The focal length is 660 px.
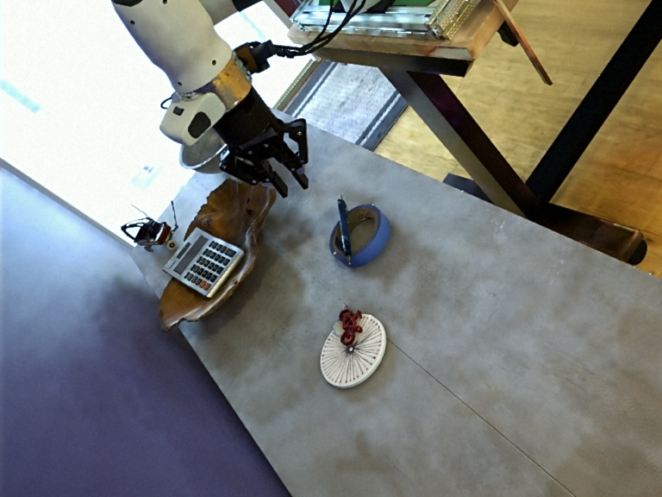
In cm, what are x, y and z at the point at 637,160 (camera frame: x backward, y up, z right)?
(-168.2, 22.2, 77.8)

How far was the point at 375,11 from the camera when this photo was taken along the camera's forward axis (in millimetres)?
1207

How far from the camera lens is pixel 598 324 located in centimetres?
67.9

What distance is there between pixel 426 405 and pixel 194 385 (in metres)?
0.405

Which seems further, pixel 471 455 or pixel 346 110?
pixel 346 110

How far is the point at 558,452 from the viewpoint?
2.086ft

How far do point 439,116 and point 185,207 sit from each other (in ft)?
1.883

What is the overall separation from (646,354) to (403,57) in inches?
30.63

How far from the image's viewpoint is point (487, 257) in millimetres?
819

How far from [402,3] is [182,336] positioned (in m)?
0.755

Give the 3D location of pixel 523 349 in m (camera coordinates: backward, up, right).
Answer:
(-0.719, -0.110, 0.209)

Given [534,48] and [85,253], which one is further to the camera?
[534,48]

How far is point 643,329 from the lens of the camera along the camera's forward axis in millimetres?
647

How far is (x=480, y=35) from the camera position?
1048 mm

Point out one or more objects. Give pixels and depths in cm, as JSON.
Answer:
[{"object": "blue pen", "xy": [342, 219], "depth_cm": 98.6}, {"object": "silver calculator", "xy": [197, 265], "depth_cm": 117.4}, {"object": "blue tape roll", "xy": [383, 221], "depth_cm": 94.9}, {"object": "red toy wagon", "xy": [165, 235], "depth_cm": 134.1}, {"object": "white dish", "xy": [343, 368], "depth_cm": 86.3}]

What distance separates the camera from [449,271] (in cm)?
84.7

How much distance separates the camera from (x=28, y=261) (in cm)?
98.5

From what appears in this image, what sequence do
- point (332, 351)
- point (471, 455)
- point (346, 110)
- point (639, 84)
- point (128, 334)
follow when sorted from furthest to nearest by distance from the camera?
point (346, 110), point (639, 84), point (128, 334), point (332, 351), point (471, 455)
